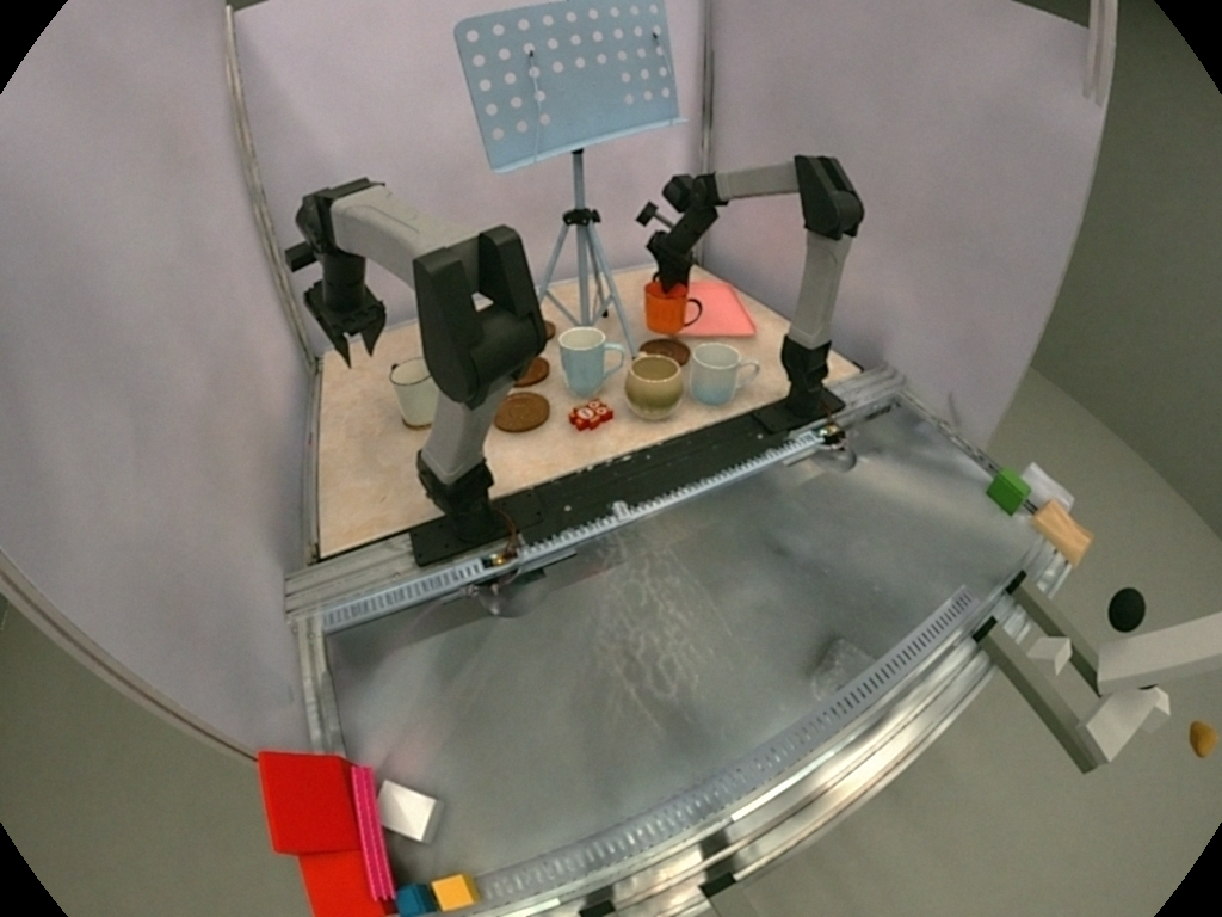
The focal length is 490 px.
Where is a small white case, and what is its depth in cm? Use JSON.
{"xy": [420, 819], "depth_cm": 36.9}
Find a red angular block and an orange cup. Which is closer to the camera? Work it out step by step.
Red angular block: pixel (328, 823), depth ≈ 31.9 cm
Orange cup: pixel (666, 315), depth ≈ 93.4 cm
Comparison: 31.9 < 93.4
Closer: red angular block
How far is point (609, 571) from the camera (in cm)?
63.4
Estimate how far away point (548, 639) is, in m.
0.561
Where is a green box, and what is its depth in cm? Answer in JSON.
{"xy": [1014, 497], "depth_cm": 64.6}
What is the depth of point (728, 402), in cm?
89.5
